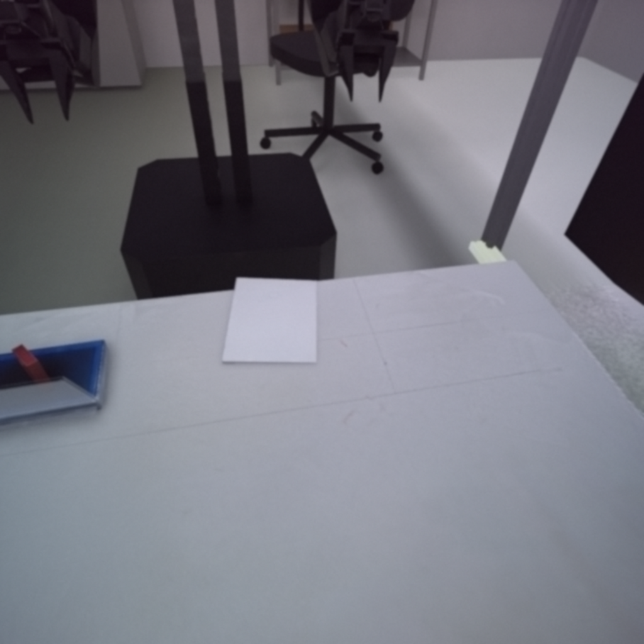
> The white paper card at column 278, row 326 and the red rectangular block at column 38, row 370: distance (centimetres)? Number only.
25.1
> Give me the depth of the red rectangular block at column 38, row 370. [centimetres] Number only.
42.4
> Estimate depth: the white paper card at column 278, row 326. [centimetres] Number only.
54.2
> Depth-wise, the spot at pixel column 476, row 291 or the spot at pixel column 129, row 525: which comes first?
spot at pixel column 129, row 525
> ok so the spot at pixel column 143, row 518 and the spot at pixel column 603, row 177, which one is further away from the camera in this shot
spot at pixel column 603, row 177
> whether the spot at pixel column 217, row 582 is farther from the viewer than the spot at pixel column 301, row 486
No.
